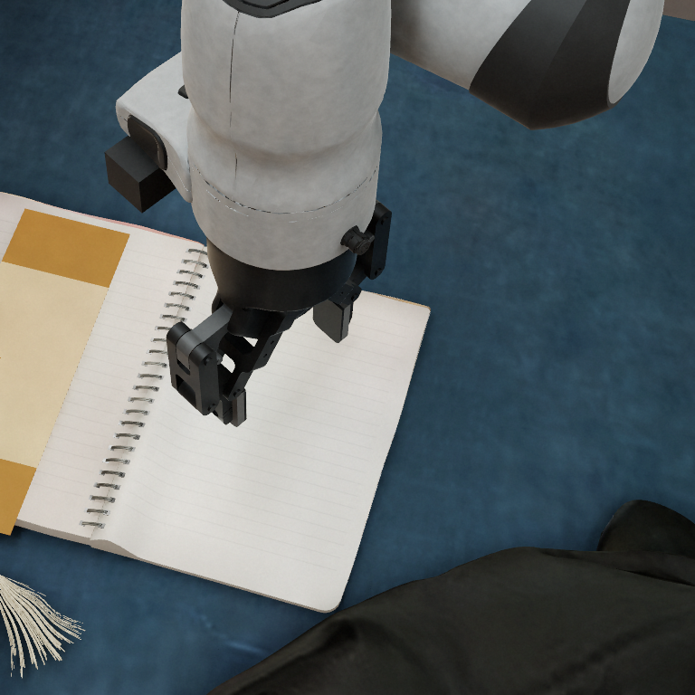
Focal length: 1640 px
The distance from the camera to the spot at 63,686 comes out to 88.5 cm.
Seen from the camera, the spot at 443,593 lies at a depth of 89.9 cm.
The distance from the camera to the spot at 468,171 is 107.8 cm.
